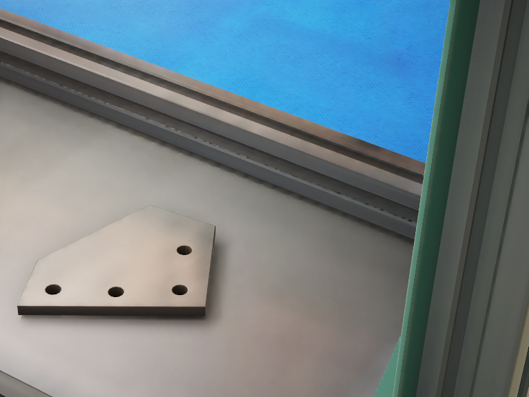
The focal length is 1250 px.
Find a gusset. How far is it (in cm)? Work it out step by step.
Pixel: (140, 246)
Opposite edges: (37, 260), (211, 260)
Size in the image = 211 - 37 = 174 px
Actual size ≈ 5.9 cm
Distance = focal length × actual size / size in the image = 1250 × 5.9 / 174 = 42.4 cm
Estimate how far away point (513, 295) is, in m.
0.216
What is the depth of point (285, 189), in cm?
46.2
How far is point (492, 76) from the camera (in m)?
0.197
